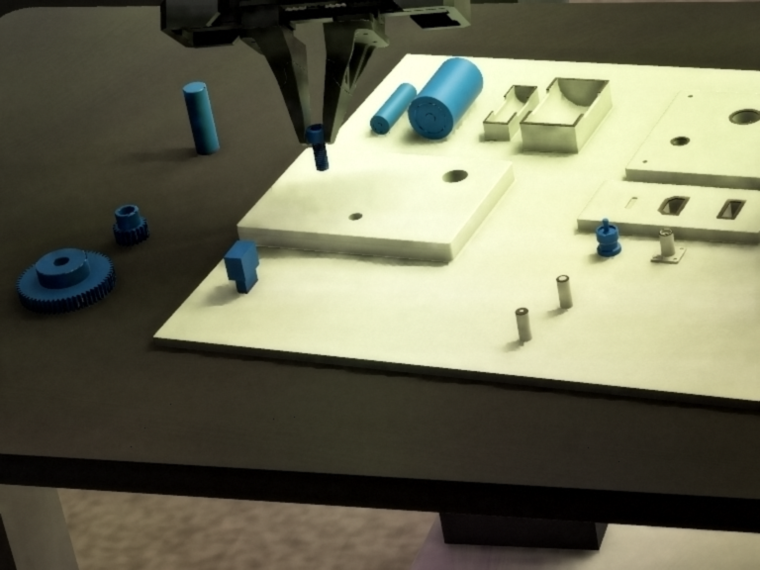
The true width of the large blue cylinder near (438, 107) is 0.03 m.
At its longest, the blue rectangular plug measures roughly 0.03 m.
